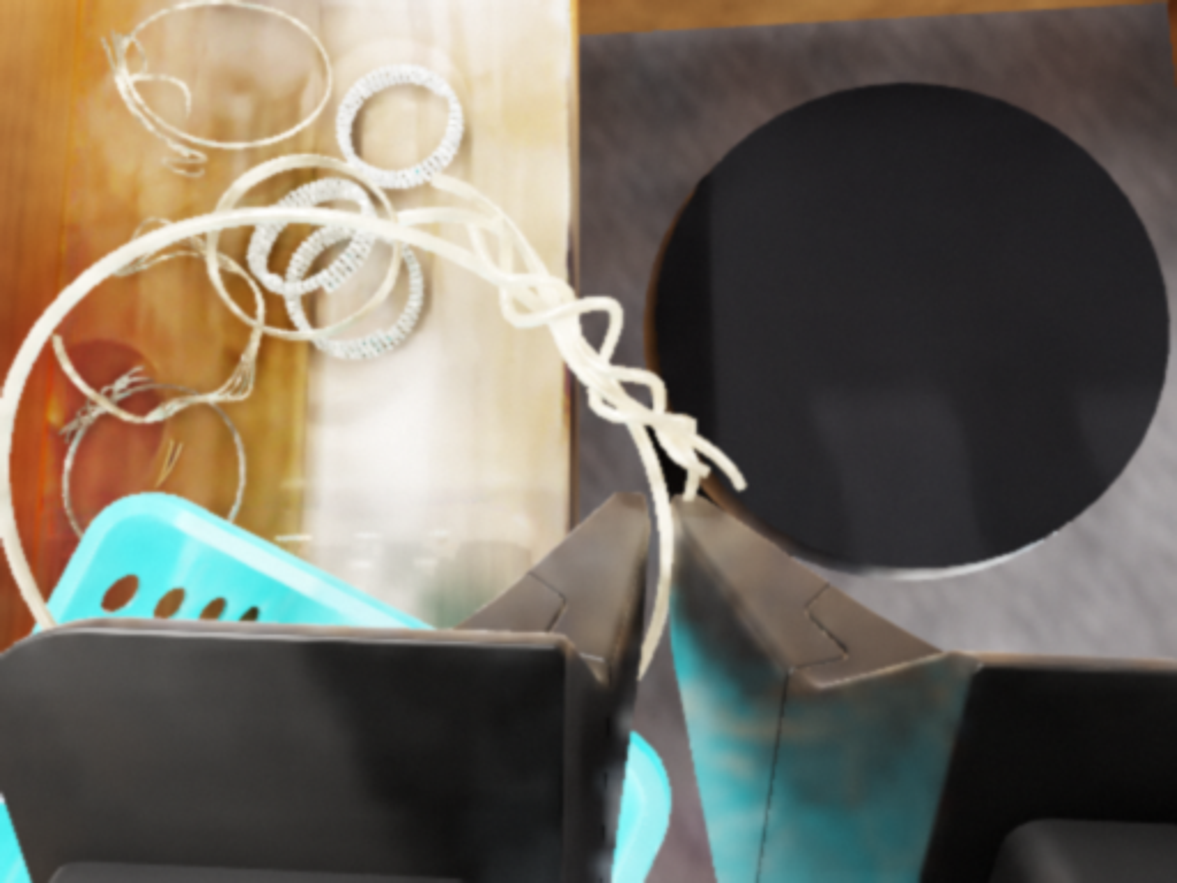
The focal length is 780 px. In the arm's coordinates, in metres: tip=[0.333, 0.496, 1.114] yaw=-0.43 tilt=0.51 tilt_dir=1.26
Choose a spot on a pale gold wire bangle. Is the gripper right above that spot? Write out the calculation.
Pale gold wire bangle: pixel (141, 118)
Spot straight below the gripper: (649, 539)
Offset right in the image ≈ -0.233 m
Offset up in the image ≈ 0.177 m
Image right, in the arm's axes = (cos(yaw), sin(yaw)) = (cos(-0.43), sin(-0.43)) = (0.909, -0.417)
Image up, in the arm's axes = (-sin(yaw), cos(yaw)) = (0.417, 0.909)
Move = offset right × image right + offset up × image up = -0.233 × (0.909, -0.417) + 0.177 × (0.417, 0.909) = (-0.138, 0.258) m
New position = tip + move = (0.333, 0.496) + (-0.138, 0.258) = (0.195, 0.754) m
Distance to move = √((-0.138)² + 0.258²) = 0.293 m
Lined up (within 0.02 m)? 0.293 ≥ 0.02, so no
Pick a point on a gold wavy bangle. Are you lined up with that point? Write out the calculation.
Gold wavy bangle: pixel (164, 412)
Spot straight below the gripper: (649, 539)
Offset right in the image ≈ -0.225 m
Offset up in the image ≈ 0.047 m
Image right, in the arm's axes = (cos(yaw), sin(yaw)) = (cos(-0.43), sin(-0.43)) = (0.909, -0.417)
Image up, in the arm's axes = (-sin(yaw), cos(yaw)) = (0.417, 0.909)
Move = offset right × image right + offset up × image up = -0.225 × (0.909, -0.417) + 0.047 × (0.417, 0.909) = (-0.185, 0.137) m
New position = tip + move = (0.333, 0.496) + (-0.185, 0.137) = (0.148, 0.633) m
Distance to move = √((-0.185)² + 0.137²) = 0.230 m
Lined up (within 0.02 m)? 0.230 ≥ 0.02, so no
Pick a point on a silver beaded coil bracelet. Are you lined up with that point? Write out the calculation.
Silver beaded coil bracelet: pixel (352, 348)
Spot straight below the gripper: (649, 539)
Offset right in the image ≈ -0.140 m
Offset up in the image ≈ 0.081 m
Image right, in the arm's axes = (cos(yaw), sin(yaw)) = (cos(-0.43), sin(-0.43)) = (0.909, -0.417)
Image up, in the arm's axes = (-sin(yaw), cos(yaw)) = (0.417, 0.909)
Move = offset right × image right + offset up × image up = -0.140 × (0.909, -0.417) + 0.081 × (0.417, 0.909) = (-0.093, 0.132) m
New position = tip + move = (0.333, 0.496) + (-0.093, 0.132) = (0.240, 0.628) m
Distance to move = √((-0.093)² + 0.132²) = 0.161 m
Lined up (within 0.02 m)? 0.161 ≥ 0.02, so no
